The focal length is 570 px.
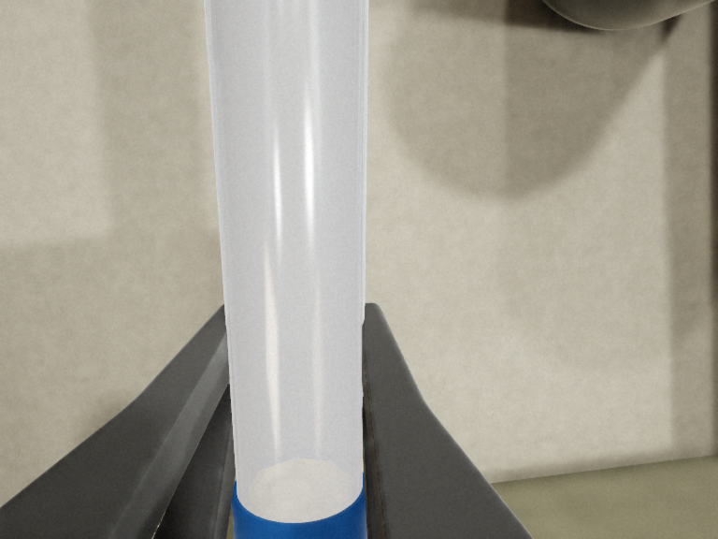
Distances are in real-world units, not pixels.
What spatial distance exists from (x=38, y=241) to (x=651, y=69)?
19.9cm

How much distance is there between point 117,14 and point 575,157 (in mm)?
146

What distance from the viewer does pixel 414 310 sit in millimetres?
188

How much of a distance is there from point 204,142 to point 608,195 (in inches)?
5.03

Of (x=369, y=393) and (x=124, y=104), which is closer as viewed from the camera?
(x=369, y=393)

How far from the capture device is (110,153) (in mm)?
179

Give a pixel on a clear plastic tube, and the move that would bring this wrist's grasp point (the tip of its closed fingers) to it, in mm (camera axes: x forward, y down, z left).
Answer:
(306,136), offset (-29, -30, -3)

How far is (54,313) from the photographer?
0.620ft

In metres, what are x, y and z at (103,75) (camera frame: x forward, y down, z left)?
(0.174, -0.059, 0.078)

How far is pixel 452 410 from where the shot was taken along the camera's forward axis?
0.195m

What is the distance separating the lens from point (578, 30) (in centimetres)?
17.0

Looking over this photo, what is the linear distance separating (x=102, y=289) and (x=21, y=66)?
7.2cm

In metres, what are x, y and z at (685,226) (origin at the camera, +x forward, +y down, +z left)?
(0.182, -0.014, -0.104)

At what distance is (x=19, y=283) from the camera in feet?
0.614

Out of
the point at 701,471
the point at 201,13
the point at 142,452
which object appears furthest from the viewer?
the point at 701,471

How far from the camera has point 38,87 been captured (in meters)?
0.175

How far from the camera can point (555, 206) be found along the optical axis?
0.181 meters

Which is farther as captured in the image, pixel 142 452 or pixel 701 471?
pixel 701 471
